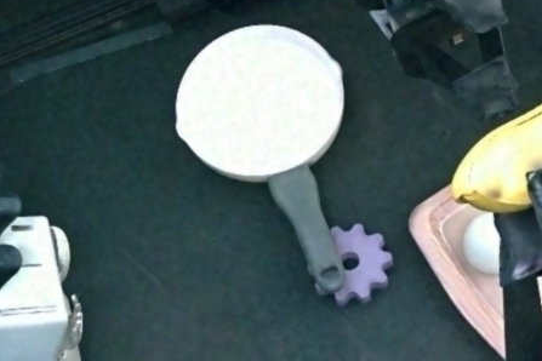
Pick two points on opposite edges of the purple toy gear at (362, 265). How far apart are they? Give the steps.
True size ≈ 5.3 cm
Opposite edges: (361, 224), (364, 303)
Apparent size = √((364 − 361)² + (303 − 224)²) = 79 px
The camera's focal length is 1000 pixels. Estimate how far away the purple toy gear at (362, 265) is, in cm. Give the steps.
Distance = focal length × true size ÷ apparent size = 1000 × 5.3 ÷ 79 = 67.1 cm
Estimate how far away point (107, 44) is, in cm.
78.4
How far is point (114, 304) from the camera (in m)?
0.645
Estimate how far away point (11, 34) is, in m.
0.778
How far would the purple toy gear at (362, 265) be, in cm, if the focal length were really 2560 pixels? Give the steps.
Distance = focal length × true size ÷ apparent size = 2560 × 5.3 ÷ 79 = 171.7 cm
